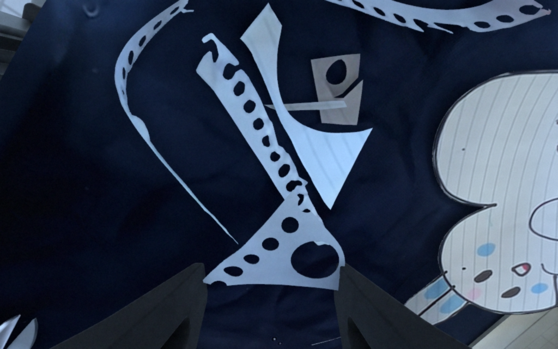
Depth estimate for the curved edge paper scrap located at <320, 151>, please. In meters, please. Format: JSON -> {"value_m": 0.123}
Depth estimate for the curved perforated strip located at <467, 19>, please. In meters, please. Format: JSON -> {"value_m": 0.101}
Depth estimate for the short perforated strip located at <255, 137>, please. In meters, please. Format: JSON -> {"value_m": 0.114}
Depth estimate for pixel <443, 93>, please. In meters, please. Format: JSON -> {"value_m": 0.124}
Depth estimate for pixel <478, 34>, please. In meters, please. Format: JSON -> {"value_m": 0.115}
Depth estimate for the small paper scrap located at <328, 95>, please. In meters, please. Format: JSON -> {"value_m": 0.112}
